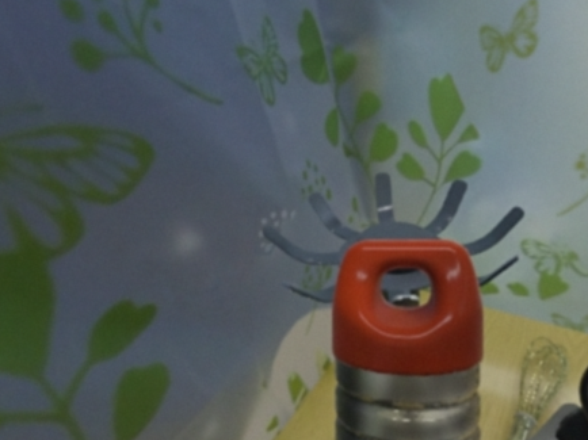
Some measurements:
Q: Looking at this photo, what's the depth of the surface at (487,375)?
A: 47.0 centimetres.
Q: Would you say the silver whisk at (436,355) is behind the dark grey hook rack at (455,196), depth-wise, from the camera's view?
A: No
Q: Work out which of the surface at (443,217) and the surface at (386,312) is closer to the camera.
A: Should be the surface at (386,312).
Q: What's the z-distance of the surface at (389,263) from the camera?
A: Its depth is about 5.9 centimetres.
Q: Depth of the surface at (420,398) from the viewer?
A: The depth is 4.7 centimetres.
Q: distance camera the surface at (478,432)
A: I'd estimate 5.1 centimetres.
